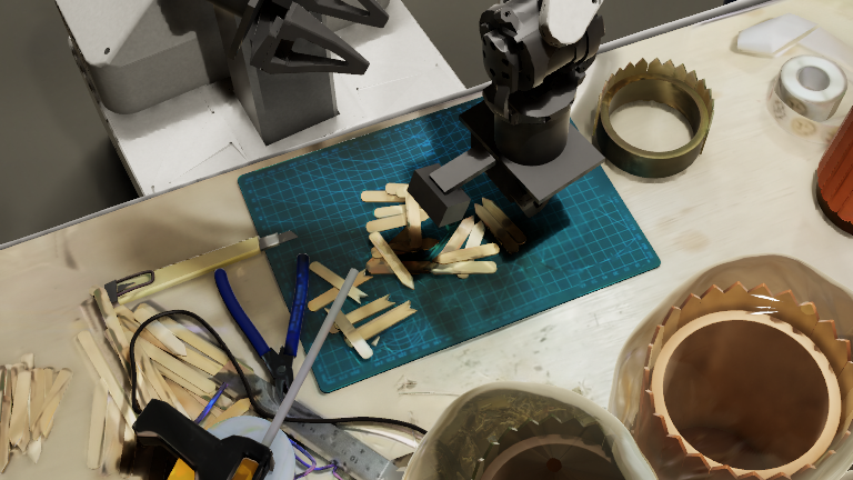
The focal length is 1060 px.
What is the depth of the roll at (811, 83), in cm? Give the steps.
Actual size ≈ 6.1 cm
Opposite edges: (779, 70), (843, 96)
Size in the image = √((843 - 779)² + (96 - 70)²) = 69 px
Distance from the camera = focal length × actual size / size in the image = 1060 × 6.1 / 69 = 93.7 cm
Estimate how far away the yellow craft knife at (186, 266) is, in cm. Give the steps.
Actual size ≈ 14.9 cm
Opposite edges: (107, 296), (277, 233)
Size in the image = √((277 - 107)² + (296 - 233)²) = 181 px
Distance from the camera = focal length × actual size / size in the image = 1060 × 14.9 / 181 = 87.3 cm
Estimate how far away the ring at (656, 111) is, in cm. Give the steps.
Actual size ≈ 10.7 cm
Opposite edges: (645, 177), (665, 62)
Size in the image = √((665 - 645)² + (177 - 62)²) = 117 px
Distance from the camera = focal length × actual size / size in the image = 1060 × 10.7 / 117 = 96.9 cm
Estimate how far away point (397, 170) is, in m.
0.949
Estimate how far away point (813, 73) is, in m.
0.983
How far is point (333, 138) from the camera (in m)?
0.971
